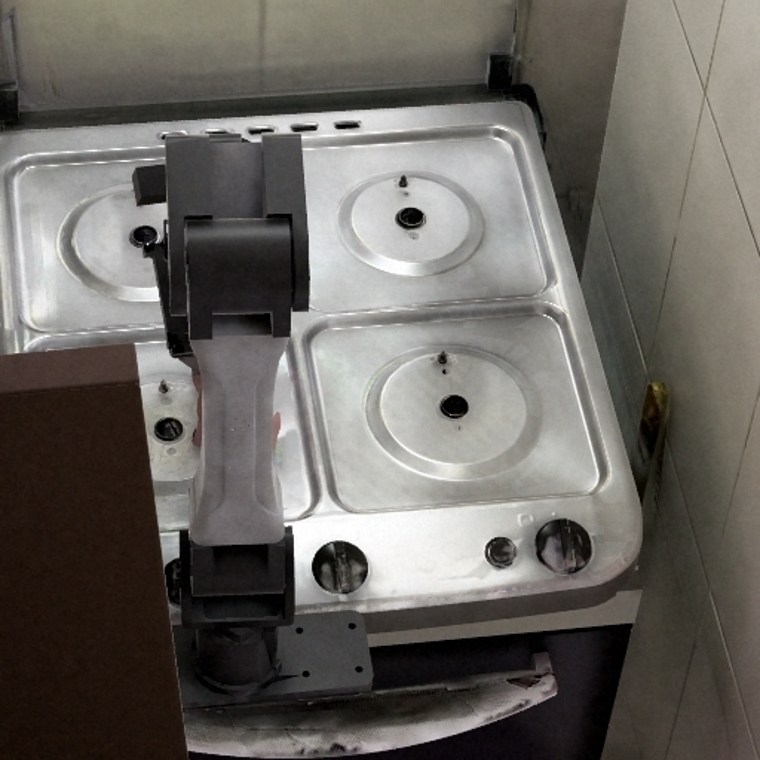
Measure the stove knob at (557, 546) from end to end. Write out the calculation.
True size ≈ 4.8 cm
Edges: (534, 546), (592, 546)
Apparent size = 592 - 534 = 58 px
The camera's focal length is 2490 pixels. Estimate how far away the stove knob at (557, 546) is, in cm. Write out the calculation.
Distance from the camera = focal length × true size / apparent size = 2490 × 4.8 / 58 = 206.1 cm
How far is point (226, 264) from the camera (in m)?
1.590
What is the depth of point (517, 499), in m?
2.091
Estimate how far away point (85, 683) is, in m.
0.757
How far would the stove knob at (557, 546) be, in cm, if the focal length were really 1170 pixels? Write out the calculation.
Distance from the camera = focal length × true size / apparent size = 1170 × 4.8 / 58 = 96.8 cm
